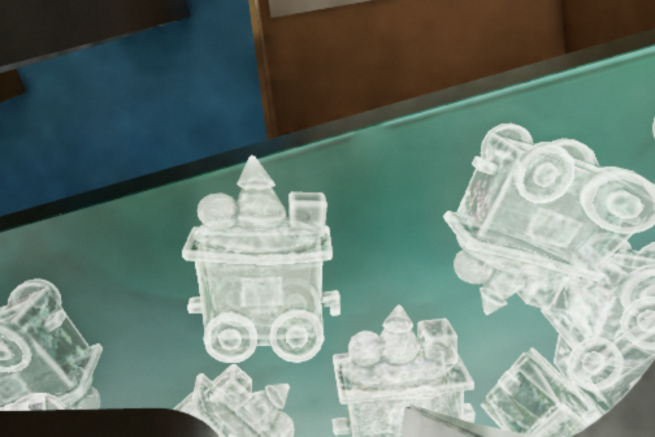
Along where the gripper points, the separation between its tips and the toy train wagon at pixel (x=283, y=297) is 6.1 cm.
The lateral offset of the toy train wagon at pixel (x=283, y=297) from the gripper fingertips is 0.4 cm to the right.
